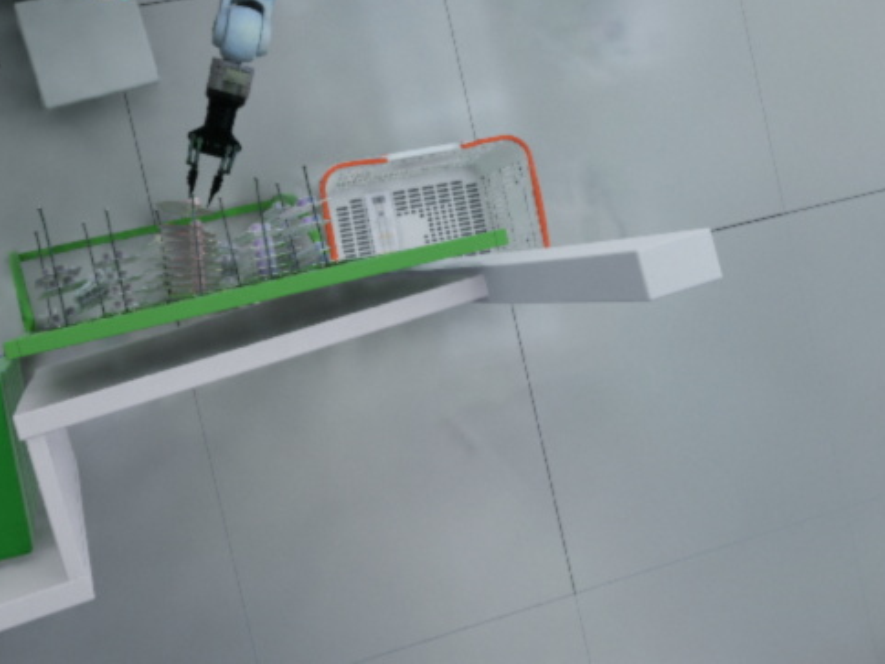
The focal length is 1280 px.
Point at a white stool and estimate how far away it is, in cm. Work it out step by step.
Pixel: (95, 52)
Endpoints: (29, 57), (144, 28)
Span in the image = sqrt((144 - 29)**2 + (57 - 28)**2) = 119 px
Actual span ~ 24.6 cm
Depth = focal length * actual span / span in the image = 1280 * 24.6 / 119 = 264.6 cm
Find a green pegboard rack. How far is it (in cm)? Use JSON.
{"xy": [22, 304], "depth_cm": 244.7}
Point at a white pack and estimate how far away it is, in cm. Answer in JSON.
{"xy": [384, 233], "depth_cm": 305.4}
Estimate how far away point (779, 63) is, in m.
3.381
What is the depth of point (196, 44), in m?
2.953
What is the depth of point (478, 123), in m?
3.143
